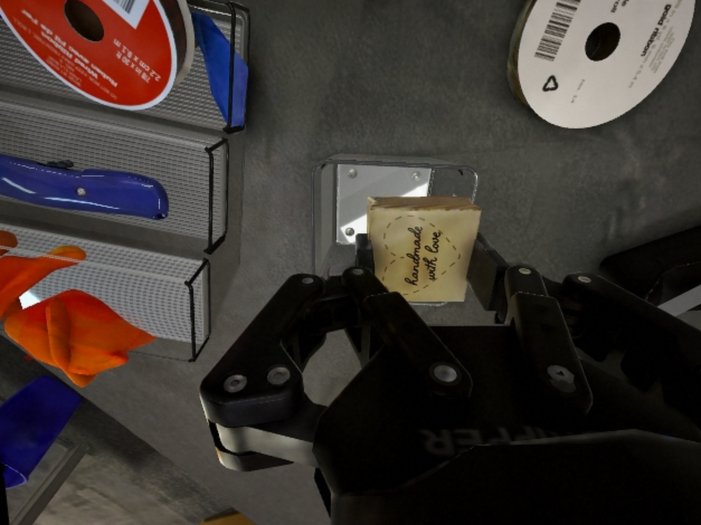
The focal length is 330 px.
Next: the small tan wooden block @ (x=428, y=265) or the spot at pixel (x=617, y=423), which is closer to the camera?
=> spot at pixel (x=617, y=423)
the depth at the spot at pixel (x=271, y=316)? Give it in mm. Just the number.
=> 99
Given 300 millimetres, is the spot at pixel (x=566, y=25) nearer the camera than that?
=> yes
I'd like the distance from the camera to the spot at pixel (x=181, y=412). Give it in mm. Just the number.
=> 427
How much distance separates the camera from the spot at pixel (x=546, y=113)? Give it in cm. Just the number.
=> 22.6
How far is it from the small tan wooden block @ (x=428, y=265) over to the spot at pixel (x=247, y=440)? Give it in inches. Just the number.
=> 4.4
